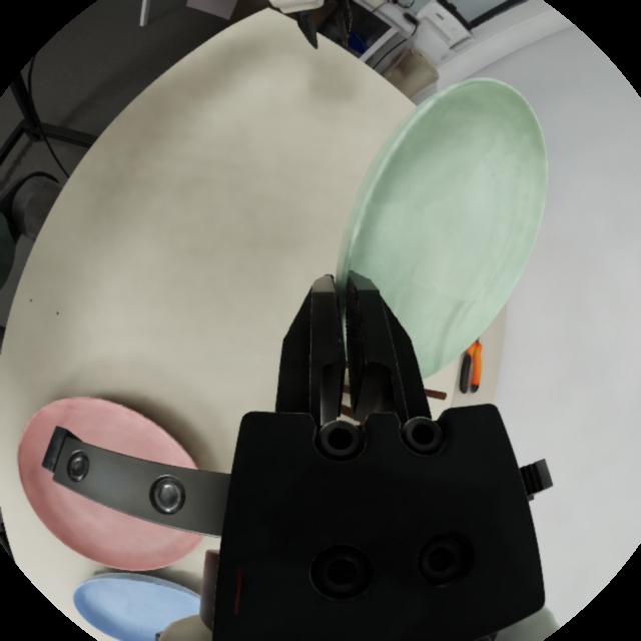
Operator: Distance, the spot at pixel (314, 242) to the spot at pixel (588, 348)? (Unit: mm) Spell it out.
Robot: five hundred sixty-seven millimetres
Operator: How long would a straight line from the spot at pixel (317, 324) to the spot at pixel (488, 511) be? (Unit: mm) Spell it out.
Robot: fifty-two millimetres
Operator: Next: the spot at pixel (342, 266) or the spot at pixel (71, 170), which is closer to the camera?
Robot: the spot at pixel (342, 266)
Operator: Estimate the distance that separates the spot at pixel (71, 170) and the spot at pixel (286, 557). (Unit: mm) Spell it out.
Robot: one thousand three hundred thirty-four millimetres
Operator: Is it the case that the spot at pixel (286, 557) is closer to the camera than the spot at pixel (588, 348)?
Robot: yes
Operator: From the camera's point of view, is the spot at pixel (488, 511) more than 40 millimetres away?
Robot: no
